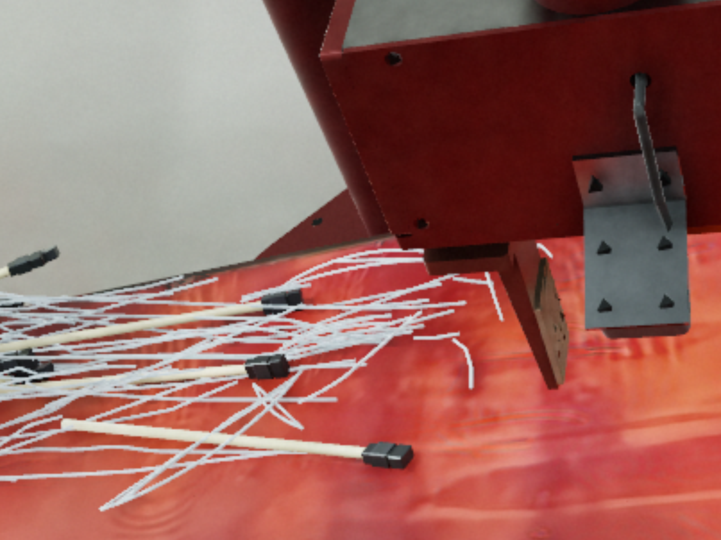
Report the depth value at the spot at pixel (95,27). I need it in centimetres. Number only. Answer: 151.9
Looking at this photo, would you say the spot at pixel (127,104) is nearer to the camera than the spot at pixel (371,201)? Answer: Nope.
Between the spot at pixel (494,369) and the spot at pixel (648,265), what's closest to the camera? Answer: spot at pixel (648,265)
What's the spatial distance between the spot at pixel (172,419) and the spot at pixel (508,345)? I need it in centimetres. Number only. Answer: 17.3
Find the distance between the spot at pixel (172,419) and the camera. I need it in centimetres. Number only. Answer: 69.5
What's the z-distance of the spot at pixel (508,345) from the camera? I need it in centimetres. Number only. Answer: 64.8
